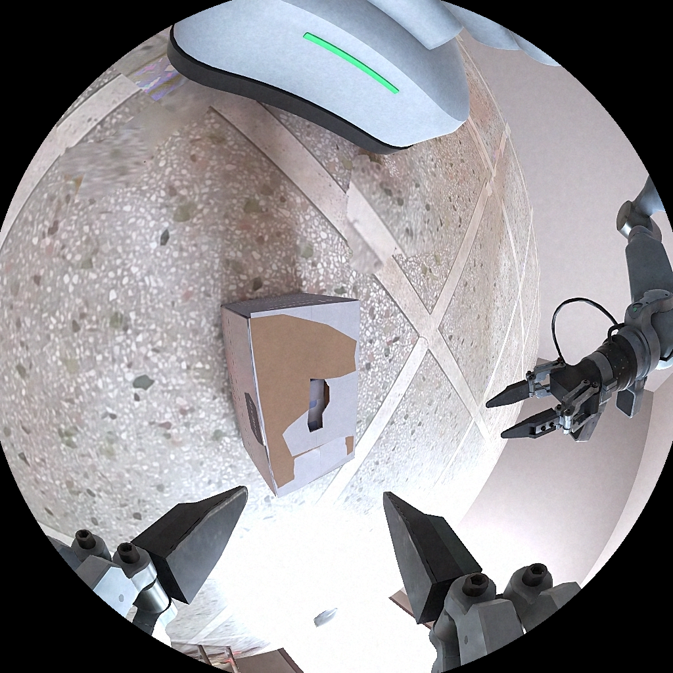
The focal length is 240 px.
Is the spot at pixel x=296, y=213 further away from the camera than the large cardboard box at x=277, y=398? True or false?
True.

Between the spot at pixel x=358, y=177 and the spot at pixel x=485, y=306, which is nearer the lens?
The spot at pixel x=358, y=177.

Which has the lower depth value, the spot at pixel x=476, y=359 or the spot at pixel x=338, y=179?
The spot at pixel x=338, y=179.

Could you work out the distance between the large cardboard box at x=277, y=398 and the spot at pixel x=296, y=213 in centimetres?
~32.2 cm.

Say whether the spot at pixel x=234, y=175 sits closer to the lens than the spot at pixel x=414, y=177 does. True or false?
True.

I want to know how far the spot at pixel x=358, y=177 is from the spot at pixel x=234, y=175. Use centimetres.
~27.7 cm.

